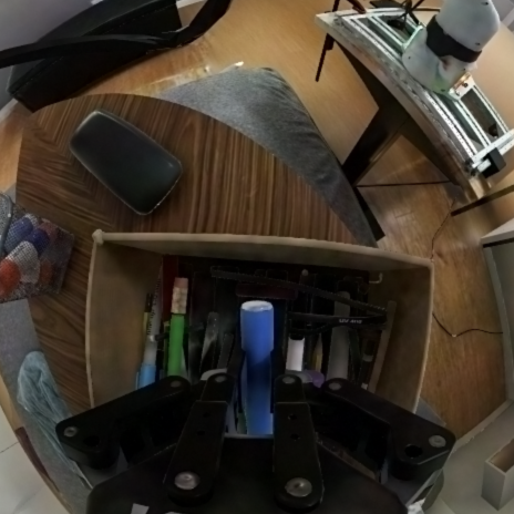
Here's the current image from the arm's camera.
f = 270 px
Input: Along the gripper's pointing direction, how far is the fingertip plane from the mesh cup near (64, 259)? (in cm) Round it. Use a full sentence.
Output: The along-axis distance from the fingertips to the mesh cup near (64, 259) works out to 9 centimetres.
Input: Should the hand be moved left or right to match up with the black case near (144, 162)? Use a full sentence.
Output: In the photo, the black case near (144, 162) is found to the left of the gripper.
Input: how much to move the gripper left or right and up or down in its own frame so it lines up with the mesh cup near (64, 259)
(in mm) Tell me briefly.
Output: Shift 221 millimetres to the left and 52 millimetres up.
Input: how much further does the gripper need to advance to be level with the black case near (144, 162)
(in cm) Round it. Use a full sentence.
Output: For the fingertips to be even with the black case near (144, 162), the arm must advance 8 centimetres.
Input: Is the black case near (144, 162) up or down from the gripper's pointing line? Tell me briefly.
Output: Go up.
